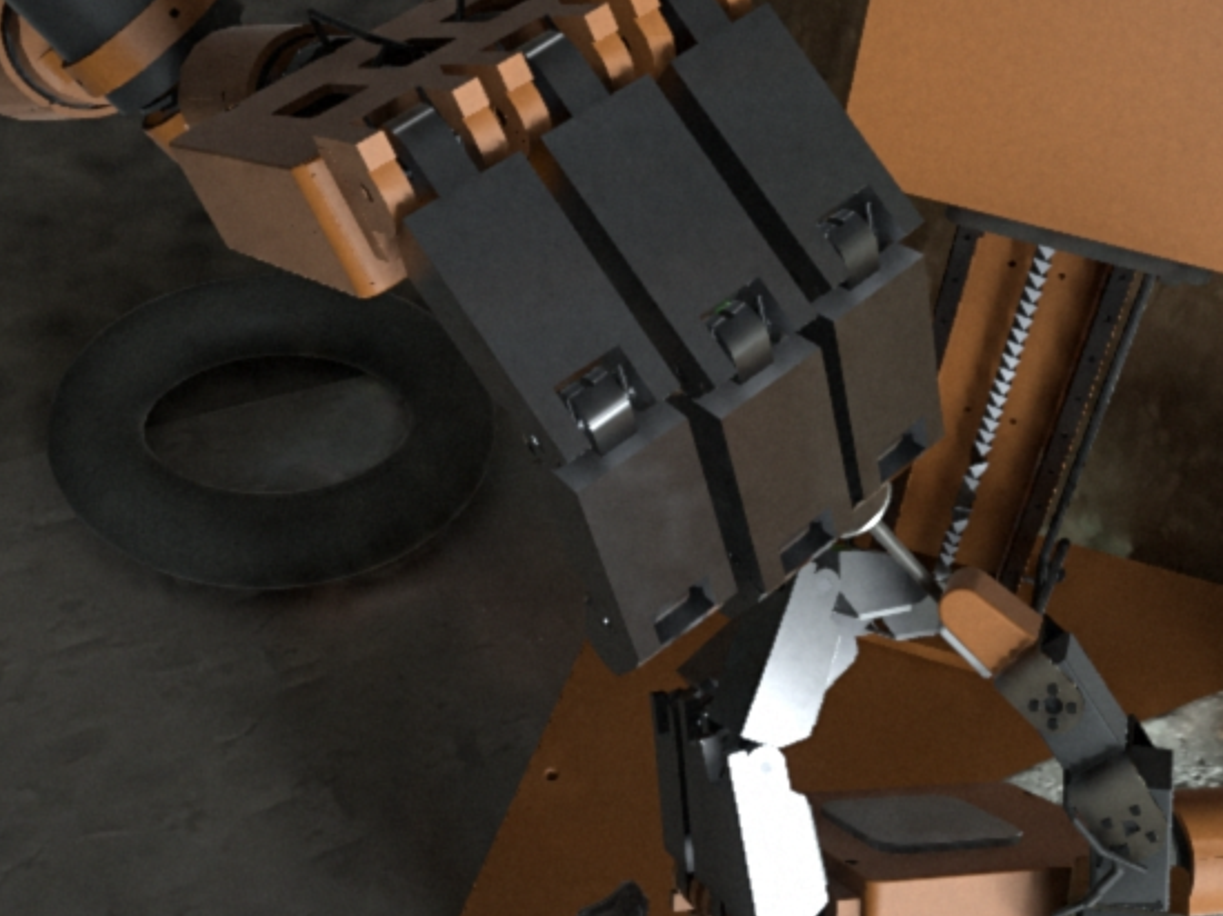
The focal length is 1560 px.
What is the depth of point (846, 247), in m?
0.37
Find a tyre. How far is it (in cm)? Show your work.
Pixel: (165, 530)
Edges: (46, 431), (495, 431)
Apparent size = 495 - 46 = 449 px
Physical size: about 52.0 cm
Distance = focal length * physical size / apparent size = 1560 * 52.0 / 449 = 180.7 cm
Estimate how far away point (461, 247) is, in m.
0.34
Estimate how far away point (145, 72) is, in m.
0.58
